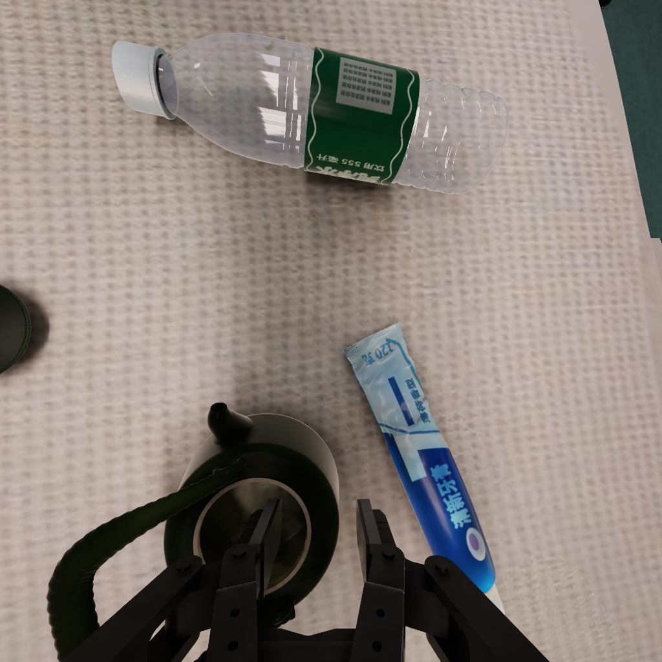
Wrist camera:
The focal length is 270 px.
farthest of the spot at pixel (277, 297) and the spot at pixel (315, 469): the spot at pixel (277, 297)
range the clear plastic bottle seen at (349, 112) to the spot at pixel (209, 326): 6.2 inches
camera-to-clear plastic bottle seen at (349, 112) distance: 6.0 inches
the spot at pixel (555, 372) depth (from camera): 9.0 inches
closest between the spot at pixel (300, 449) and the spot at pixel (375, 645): the spot at pixel (375, 645)
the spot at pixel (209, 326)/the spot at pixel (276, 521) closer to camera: the spot at pixel (276, 521)
